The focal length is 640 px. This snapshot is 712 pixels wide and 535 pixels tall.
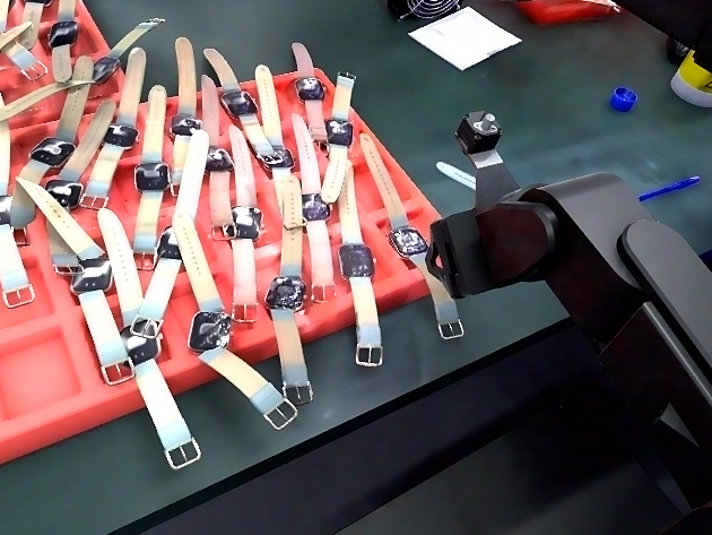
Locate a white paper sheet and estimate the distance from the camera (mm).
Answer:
[497,40], 1004 mm

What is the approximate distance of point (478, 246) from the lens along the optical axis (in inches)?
19.85

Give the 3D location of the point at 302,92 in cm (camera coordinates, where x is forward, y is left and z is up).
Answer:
(80.4, 6.7, 21.9)

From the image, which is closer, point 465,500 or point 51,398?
point 51,398

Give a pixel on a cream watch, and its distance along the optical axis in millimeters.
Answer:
(401, 230), 683 millimeters

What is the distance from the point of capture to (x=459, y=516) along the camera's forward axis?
102.8cm

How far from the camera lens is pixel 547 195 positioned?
415 millimetres

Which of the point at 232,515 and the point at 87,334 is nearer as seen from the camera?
the point at 87,334

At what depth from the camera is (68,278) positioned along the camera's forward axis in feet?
1.965

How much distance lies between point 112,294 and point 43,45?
0.414 metres

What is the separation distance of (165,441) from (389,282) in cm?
25.6

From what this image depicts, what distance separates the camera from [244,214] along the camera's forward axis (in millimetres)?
655

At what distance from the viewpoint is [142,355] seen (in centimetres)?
54.1

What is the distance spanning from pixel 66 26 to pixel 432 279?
1.853 feet

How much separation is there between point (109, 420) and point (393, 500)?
0.614 metres

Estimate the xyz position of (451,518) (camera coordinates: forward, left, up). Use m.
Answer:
(1.024, -0.153, -0.401)

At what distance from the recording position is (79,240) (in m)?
0.600

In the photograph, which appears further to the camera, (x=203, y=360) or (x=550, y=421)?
(x=550, y=421)

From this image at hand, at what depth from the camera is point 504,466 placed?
109.3 centimetres
